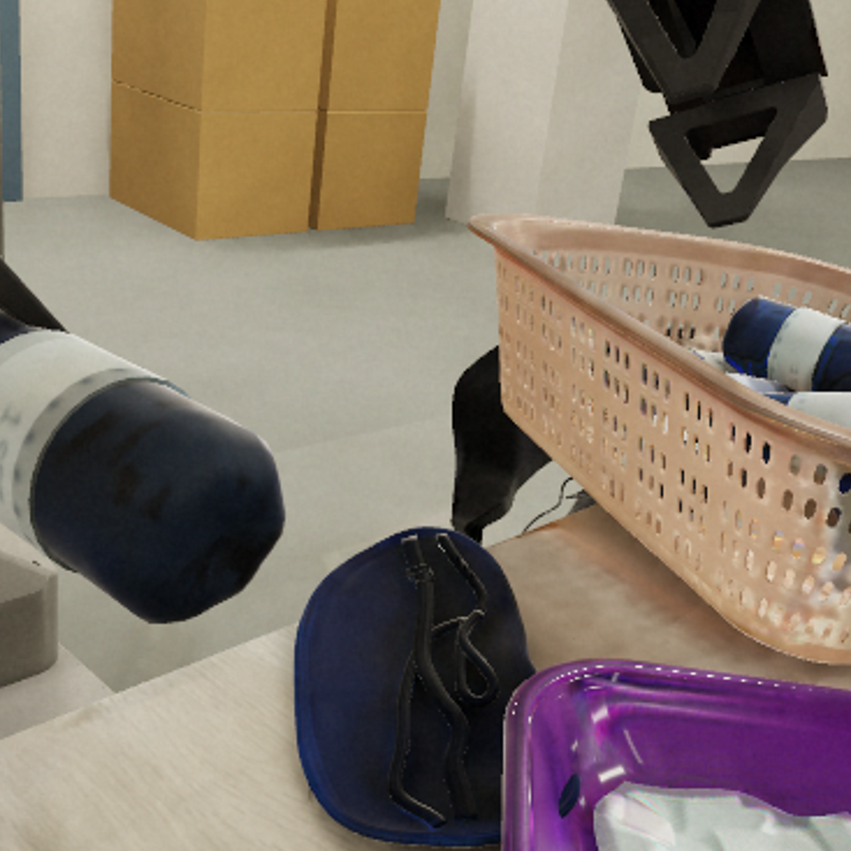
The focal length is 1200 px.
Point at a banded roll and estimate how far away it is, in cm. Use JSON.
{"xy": [142, 506], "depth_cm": 20.1}
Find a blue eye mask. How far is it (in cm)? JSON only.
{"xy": [441, 629], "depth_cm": 46.0}
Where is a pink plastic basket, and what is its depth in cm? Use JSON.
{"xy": [810, 573], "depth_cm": 46.0}
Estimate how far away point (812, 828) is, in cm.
37.9
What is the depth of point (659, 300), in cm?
75.8
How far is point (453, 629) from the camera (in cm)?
46.5
